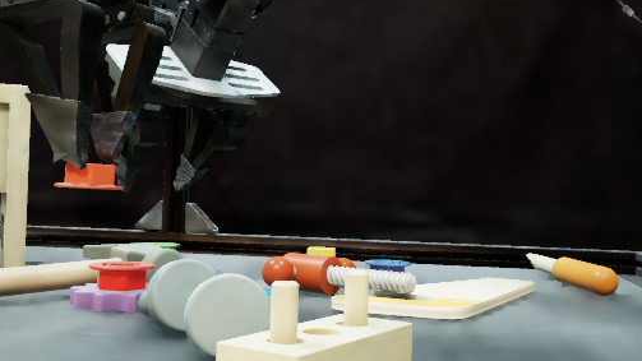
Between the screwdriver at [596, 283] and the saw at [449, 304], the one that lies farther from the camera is the screwdriver.
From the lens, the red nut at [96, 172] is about 408 millimetres away.
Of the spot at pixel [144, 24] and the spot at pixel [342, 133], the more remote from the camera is the spot at pixel [342, 133].
